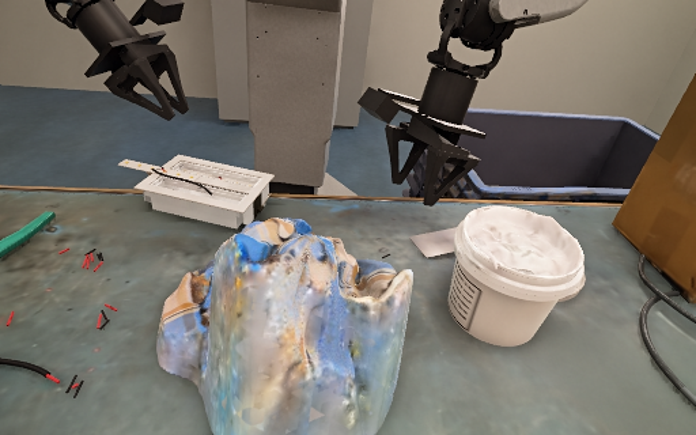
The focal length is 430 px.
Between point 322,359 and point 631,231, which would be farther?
point 631,231

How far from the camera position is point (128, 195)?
1.985ft

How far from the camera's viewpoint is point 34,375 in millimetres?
368

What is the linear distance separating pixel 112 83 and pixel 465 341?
0.53m

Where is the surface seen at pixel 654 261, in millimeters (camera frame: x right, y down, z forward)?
(424, 61, 590)

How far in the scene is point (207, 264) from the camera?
48.9 centimetres

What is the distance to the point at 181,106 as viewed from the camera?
1.972 ft

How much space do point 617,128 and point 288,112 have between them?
918 millimetres

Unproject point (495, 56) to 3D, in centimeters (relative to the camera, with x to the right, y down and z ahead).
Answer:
(17.2, -18.8, 49.8)

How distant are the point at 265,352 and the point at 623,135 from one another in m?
1.24

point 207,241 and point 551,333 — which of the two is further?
point 207,241

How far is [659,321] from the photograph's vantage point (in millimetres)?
505

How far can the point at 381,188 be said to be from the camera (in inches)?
90.43

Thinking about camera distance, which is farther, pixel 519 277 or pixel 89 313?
pixel 89 313

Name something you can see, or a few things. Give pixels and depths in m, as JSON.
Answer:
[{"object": "green wire stripper pliers", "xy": [14, 242], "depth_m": 0.487}, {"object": "flat rectangular sheet", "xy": [441, 244], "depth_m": 0.577}, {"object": "dark cable", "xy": [645, 332], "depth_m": 0.477}, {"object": "blue checked cloth", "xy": [248, 326], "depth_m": 0.311}, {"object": "white led strip", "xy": [181, 174], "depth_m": 0.589}, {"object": "white tub", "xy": [526, 273], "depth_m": 0.383}]

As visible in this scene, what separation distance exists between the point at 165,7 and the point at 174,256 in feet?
0.96

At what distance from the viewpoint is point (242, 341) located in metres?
0.31

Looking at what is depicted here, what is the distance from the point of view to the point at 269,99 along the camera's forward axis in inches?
35.89
